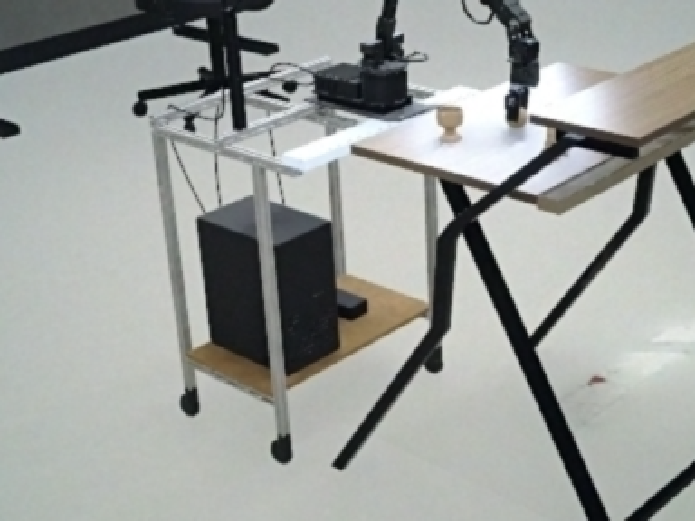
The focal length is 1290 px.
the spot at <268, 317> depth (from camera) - 2.54m
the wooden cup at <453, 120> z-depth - 2.28m
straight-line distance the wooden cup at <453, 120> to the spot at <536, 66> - 0.17m
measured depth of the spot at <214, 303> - 2.76m
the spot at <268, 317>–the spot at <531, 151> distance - 0.64m
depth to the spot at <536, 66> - 2.26m
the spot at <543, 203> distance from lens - 2.05m
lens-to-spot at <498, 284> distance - 2.18m
